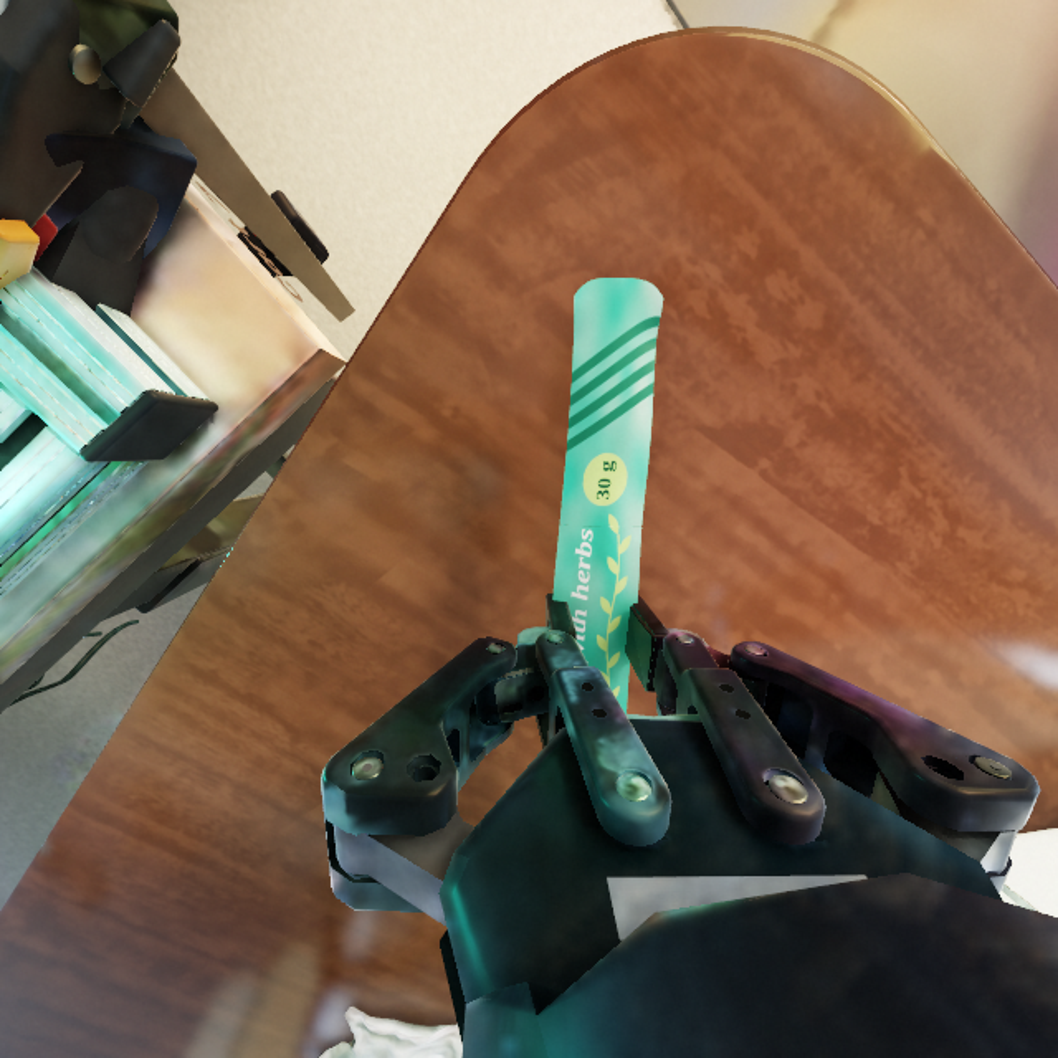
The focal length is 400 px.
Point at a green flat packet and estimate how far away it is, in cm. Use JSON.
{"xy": [629, 366], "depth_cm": 13.9}
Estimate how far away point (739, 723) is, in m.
0.081
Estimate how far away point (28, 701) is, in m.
1.001
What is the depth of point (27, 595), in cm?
20.0
